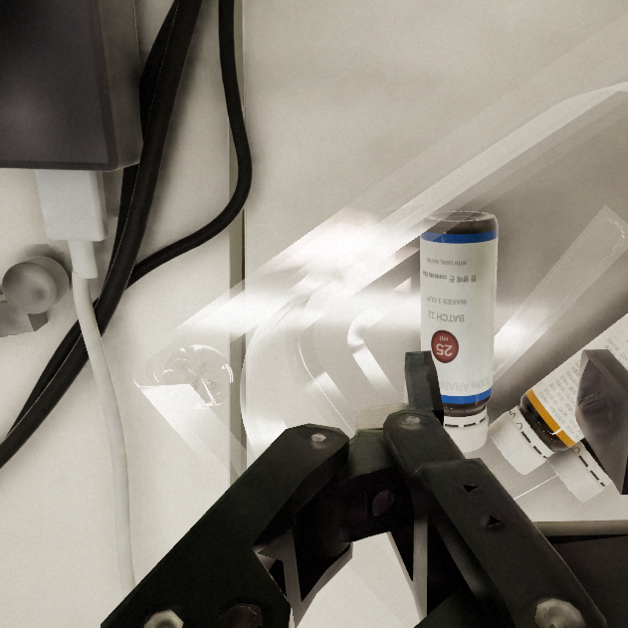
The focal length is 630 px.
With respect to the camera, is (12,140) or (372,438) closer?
(372,438)

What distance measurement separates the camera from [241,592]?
83mm

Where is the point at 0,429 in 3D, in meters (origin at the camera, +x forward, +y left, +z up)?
(0.245, 0.114, -0.043)

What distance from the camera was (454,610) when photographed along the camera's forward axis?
81 mm

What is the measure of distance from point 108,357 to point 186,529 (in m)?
0.077

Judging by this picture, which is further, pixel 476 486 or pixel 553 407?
pixel 553 407

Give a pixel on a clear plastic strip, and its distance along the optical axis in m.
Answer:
(528, 322), 0.213 m

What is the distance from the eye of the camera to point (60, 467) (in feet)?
0.817

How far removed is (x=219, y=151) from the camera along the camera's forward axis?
20.7 cm

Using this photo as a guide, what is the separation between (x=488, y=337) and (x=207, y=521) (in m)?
0.123

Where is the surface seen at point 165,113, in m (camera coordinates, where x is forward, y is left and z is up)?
(0.191, 0.042, 0.057)

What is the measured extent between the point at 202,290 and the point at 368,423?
10.5cm

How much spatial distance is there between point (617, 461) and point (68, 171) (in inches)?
6.57

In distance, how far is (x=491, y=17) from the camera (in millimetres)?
189

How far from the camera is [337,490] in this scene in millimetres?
117

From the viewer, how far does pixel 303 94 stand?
0.655 ft

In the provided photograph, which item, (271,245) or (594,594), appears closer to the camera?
(594,594)

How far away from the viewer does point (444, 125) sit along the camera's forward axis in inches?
7.85
